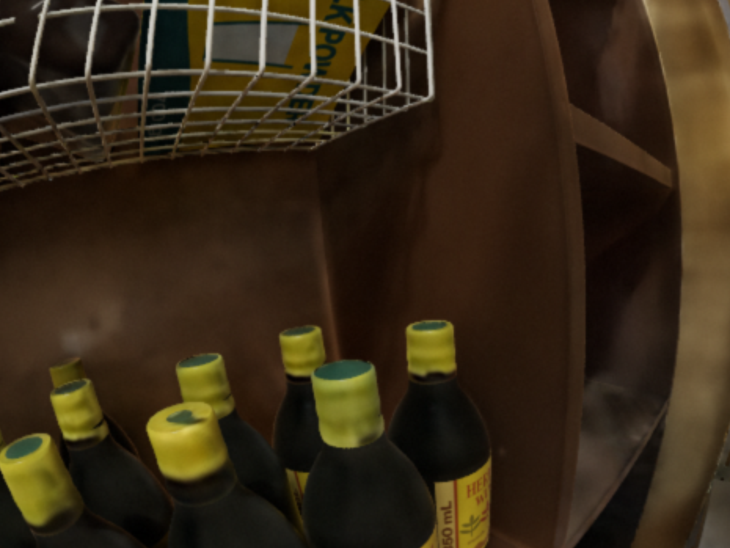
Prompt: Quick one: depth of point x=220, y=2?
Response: 16.8 centimetres.

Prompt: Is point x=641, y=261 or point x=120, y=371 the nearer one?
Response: Point x=120, y=371.

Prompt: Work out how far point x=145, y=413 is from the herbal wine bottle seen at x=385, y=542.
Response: 24.7 centimetres.

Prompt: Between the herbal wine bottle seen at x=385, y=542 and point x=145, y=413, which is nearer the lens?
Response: The herbal wine bottle seen at x=385, y=542.

